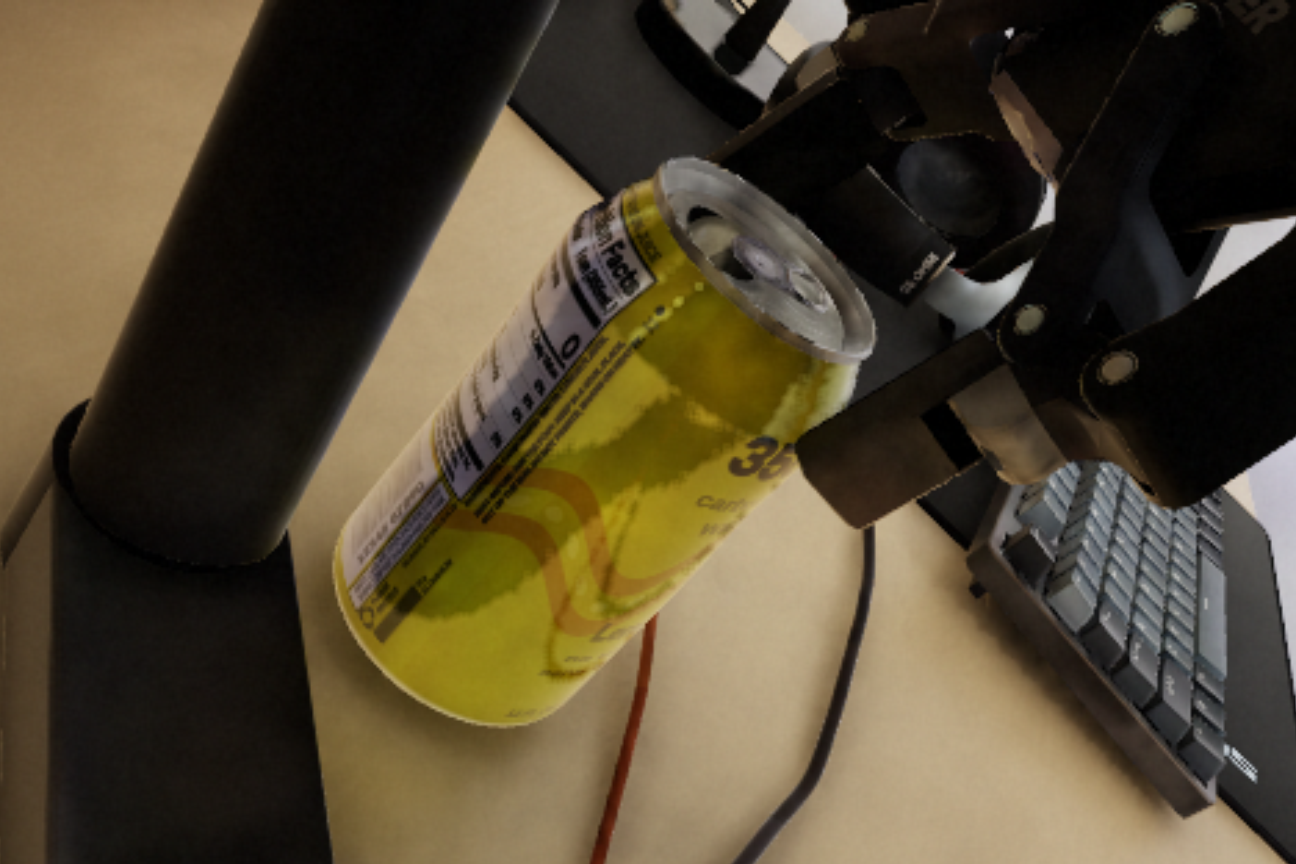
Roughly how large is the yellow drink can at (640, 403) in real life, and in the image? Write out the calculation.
Actual size ≈ 13.0 cm
Edge pixels: (413, 697), (789, 211)
Size in the image = sqrt((789 - 413)^2 + (697 - 211)^2) = 614 px
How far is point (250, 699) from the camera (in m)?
0.22
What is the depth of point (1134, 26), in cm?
22.0
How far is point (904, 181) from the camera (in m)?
0.76
